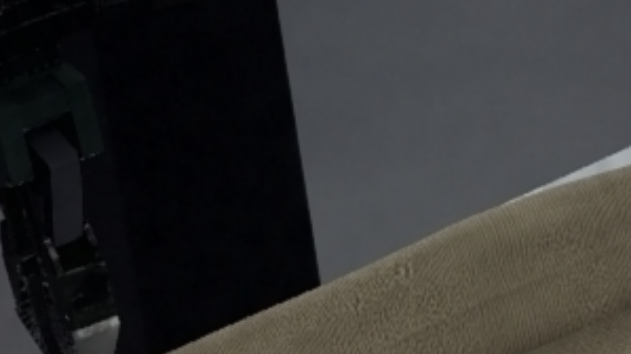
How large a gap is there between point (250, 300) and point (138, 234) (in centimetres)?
11.4

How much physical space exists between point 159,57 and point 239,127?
0.301ft

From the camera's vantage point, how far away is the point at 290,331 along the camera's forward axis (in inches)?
93.42

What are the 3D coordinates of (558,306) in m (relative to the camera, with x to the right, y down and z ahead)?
(0.136, 0.073, 2.465)

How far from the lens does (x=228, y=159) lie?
3.10 m

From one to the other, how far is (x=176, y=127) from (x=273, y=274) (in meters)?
0.15

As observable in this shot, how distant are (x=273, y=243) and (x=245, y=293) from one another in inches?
1.62

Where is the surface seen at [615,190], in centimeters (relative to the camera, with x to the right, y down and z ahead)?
(16.8, 0.8, 246.4)

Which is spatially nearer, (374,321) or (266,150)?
(374,321)

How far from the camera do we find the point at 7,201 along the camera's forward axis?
2.28 m

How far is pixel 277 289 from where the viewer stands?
3.16 metres

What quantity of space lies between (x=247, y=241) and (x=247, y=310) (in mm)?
53

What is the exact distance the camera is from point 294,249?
3.16 m

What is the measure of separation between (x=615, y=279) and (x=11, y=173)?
416 millimetres

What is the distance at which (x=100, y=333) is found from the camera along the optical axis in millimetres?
2269

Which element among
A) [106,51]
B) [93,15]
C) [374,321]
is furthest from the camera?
[106,51]

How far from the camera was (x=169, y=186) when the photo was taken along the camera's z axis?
3.08 meters

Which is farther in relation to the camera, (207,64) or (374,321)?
(207,64)

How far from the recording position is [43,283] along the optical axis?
2.27 metres

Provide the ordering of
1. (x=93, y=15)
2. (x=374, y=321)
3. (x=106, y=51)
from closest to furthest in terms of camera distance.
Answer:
(x=93, y=15) → (x=374, y=321) → (x=106, y=51)

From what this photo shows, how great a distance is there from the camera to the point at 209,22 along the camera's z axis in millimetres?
3058

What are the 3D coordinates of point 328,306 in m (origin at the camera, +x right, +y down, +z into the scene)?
(0.007, 0.071, 2.386)
